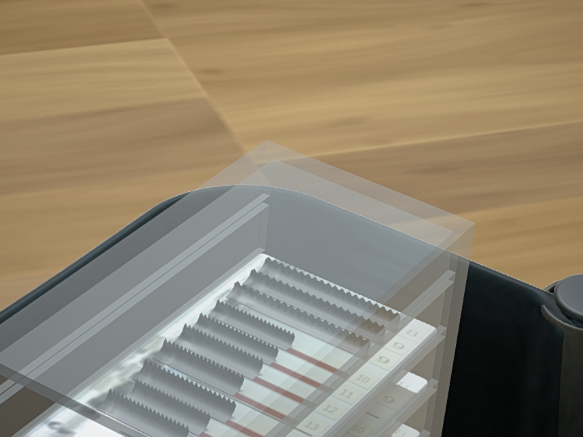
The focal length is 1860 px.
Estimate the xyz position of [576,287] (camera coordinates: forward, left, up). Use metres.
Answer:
(0.448, -0.069, -0.017)

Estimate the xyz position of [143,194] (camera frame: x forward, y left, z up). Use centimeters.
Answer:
(184.1, 14.6, 2.4)

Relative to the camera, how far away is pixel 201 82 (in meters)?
2.05

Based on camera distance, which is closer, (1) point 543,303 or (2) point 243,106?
(1) point 543,303

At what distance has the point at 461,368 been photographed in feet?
1.54

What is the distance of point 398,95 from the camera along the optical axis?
6.750 ft

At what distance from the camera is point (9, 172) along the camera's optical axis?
1.85m

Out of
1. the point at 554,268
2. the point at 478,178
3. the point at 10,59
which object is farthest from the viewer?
the point at 10,59

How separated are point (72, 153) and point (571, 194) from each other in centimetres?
51.1

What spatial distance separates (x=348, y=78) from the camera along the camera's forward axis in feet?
6.83

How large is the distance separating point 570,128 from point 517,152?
0.294 feet

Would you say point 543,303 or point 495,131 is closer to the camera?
point 543,303

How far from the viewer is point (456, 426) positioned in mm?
477

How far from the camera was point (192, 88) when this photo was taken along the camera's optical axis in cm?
203.3

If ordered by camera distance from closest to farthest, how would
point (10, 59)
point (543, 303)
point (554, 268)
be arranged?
point (543, 303) → point (554, 268) → point (10, 59)

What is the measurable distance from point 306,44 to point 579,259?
49.2 centimetres

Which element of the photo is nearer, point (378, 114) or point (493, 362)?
point (493, 362)

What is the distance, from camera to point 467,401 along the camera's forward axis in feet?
1.55

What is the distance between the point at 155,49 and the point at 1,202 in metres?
0.37

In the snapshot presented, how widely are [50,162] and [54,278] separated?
1454 millimetres

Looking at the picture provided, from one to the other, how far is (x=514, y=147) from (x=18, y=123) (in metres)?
0.53

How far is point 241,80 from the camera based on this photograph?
6.753 ft

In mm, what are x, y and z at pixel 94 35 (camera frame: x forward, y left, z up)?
(2121, 225, 209)
